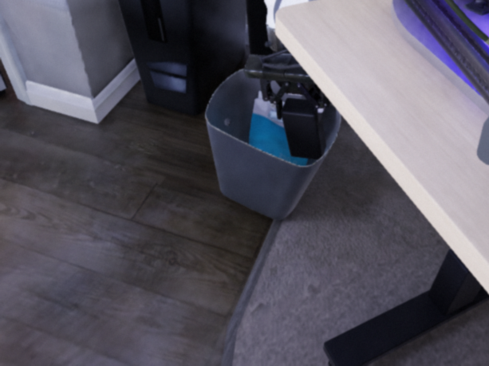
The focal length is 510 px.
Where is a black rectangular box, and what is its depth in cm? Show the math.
Pixel: (299, 120)
Endpoints: (284, 131), (323, 125)
Apparent size = √((323 − 284)² + (131 − 125)²) = 39 px
Actual size ≈ 8.4 cm
Distance from the camera = focal length × actual size / apparent size = 510 × 8.4 / 39 = 109.8 cm
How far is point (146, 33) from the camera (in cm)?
134.4
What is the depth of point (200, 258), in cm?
119.3
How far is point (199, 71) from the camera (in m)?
1.432
